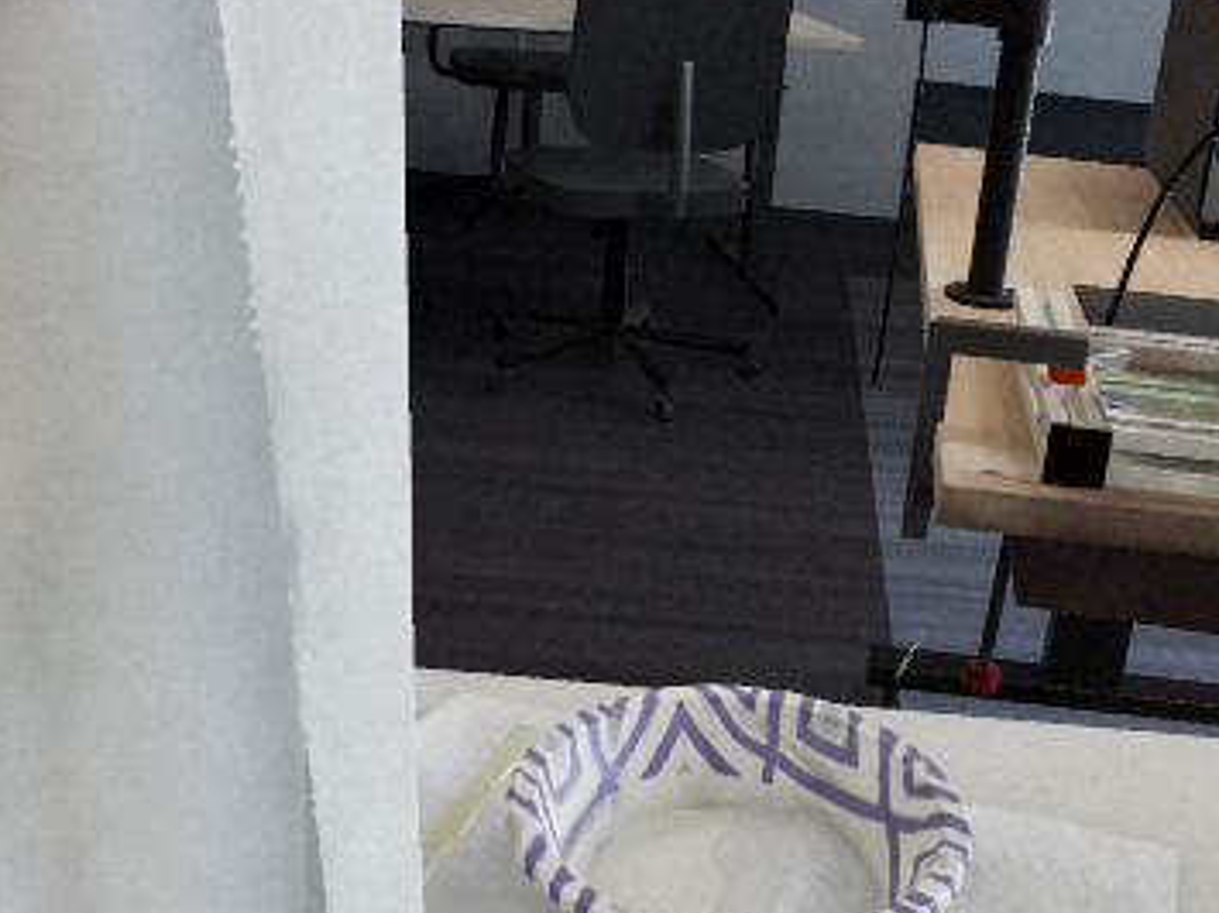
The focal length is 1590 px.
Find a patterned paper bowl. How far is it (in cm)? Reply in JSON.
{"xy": [568, 787], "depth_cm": 53.0}
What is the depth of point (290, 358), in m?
0.231
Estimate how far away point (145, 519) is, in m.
0.252
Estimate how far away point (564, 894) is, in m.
0.460
